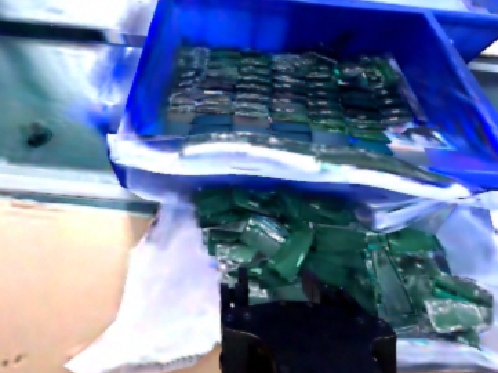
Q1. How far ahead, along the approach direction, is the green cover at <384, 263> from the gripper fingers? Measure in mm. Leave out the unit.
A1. 123

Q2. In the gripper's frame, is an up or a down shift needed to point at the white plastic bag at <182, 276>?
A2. down

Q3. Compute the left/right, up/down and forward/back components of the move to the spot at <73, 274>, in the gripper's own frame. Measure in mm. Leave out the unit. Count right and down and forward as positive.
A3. [-255, 48, 113]

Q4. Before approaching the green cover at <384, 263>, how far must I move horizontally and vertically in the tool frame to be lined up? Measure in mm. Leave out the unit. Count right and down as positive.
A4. [183, 36]

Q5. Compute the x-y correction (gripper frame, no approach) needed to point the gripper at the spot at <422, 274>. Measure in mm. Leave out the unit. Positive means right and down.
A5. [239, 52]

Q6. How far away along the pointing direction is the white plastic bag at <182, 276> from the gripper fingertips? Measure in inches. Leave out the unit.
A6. 4.7

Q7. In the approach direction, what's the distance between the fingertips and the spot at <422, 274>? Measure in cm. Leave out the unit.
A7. 12.7

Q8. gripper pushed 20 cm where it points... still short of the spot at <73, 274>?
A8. no

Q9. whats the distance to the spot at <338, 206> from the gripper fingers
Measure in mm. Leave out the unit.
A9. 225

